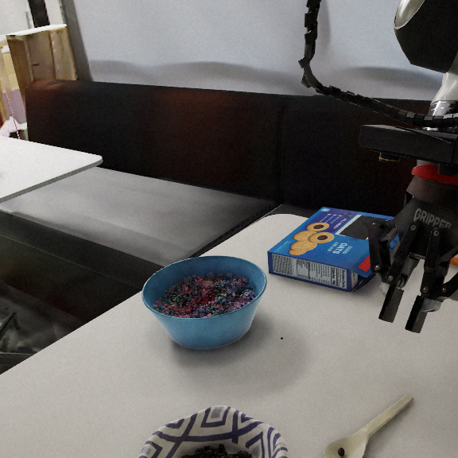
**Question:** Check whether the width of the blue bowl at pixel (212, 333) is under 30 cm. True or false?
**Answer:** True.

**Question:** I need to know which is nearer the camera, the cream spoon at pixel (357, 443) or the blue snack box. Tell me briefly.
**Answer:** The cream spoon, it seems.

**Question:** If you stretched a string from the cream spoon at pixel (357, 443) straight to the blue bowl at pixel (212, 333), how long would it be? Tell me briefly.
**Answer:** approx 23.7 cm

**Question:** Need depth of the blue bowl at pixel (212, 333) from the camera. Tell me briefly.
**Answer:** 78.4 cm from the camera.

